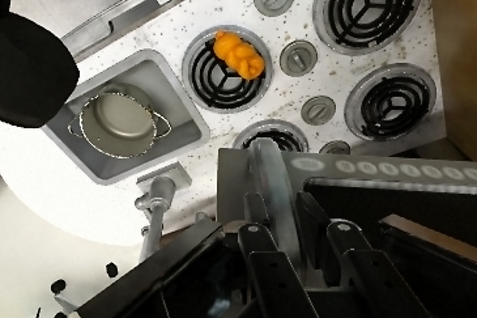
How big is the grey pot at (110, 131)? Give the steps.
Physical size ≈ 13.6 cm
Edge pixels: (94, 147), (151, 97)
Size in the image = √((151 − 94)² + (147 − 97)²) = 76 px
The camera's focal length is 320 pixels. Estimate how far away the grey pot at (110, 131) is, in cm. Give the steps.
Depth = focal length × physical size / size in the image = 320 × 13.6 / 76 = 57.3 cm
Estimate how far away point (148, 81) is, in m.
0.559
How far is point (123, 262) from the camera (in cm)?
171.7
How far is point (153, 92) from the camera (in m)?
0.570
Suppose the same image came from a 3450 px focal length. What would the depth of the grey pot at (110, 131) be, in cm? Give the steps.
Depth = focal length × physical size / size in the image = 3450 × 13.6 / 76 = 617.4 cm
